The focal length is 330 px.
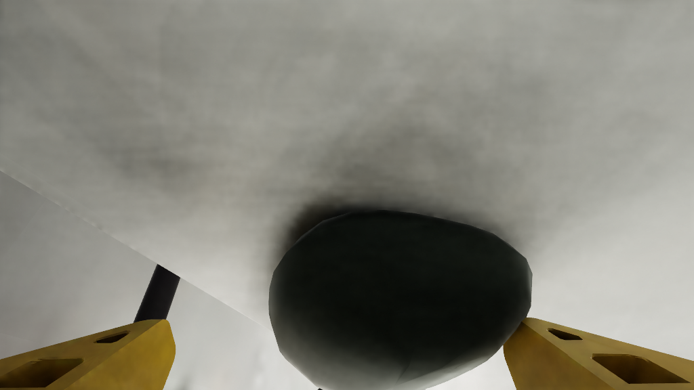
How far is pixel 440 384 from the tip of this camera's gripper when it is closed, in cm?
19.0

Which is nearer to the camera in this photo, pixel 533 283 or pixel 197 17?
pixel 197 17

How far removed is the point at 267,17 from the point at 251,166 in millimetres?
28

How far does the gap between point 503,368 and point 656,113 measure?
191mm

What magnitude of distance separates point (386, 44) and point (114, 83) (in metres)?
0.041

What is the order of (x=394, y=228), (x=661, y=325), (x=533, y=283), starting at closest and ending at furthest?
(x=394, y=228)
(x=533, y=283)
(x=661, y=325)

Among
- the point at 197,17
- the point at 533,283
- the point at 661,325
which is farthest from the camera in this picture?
the point at 661,325

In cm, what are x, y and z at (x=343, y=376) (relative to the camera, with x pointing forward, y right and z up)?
(9.2, -0.1, -5.1)

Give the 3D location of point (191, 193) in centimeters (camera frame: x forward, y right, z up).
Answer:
(6.9, -3.3, 0.0)

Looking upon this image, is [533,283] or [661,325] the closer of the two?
[533,283]

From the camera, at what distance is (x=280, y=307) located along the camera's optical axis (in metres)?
0.084

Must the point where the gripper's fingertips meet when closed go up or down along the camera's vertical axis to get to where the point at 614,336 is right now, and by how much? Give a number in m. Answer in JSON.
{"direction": "down", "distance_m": 0.025}

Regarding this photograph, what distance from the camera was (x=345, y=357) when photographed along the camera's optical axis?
80 millimetres

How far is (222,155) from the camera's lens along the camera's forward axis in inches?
2.38

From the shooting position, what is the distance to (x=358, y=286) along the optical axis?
0.066m

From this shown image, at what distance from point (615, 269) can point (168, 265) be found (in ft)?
0.426

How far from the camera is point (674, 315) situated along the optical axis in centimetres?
12.6

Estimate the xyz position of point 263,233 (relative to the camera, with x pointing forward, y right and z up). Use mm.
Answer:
(81, -21, -9)

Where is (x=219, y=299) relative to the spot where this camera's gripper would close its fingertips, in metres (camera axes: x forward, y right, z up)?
(0.022, -0.042, 0.002)

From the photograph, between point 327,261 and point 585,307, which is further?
point 585,307

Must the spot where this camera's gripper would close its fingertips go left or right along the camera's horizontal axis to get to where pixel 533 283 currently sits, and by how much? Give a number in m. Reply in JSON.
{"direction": "right", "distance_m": 0.062}

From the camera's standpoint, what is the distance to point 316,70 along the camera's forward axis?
1.87 inches

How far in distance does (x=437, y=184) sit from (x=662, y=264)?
80 millimetres

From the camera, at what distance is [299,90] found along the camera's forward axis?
0.050m

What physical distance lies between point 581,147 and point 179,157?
73mm

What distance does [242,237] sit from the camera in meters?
0.082

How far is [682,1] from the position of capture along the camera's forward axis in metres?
0.040
